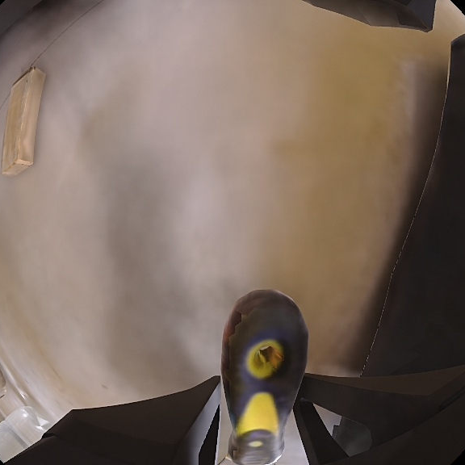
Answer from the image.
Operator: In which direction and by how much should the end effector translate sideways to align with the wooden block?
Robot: Probably 18.0 centimetres left.
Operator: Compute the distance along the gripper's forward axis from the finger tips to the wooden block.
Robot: About 1.1 centimetres along the axis.
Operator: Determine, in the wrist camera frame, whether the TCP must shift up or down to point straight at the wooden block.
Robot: It has to go up to point at the wooden block.
